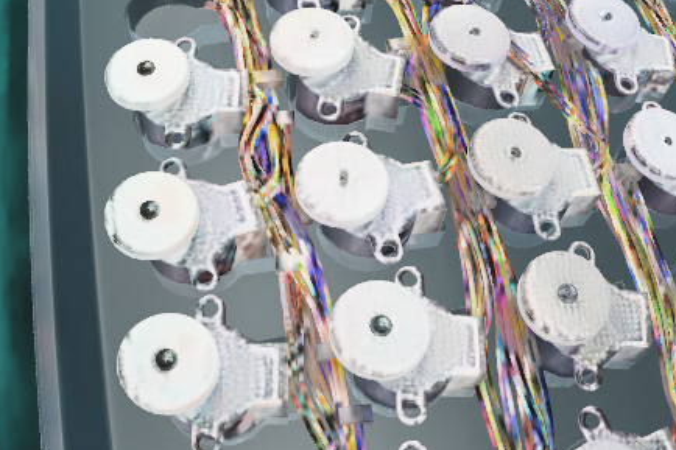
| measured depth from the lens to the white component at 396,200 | 18.8 cm |
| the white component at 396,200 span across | 2.6 cm |
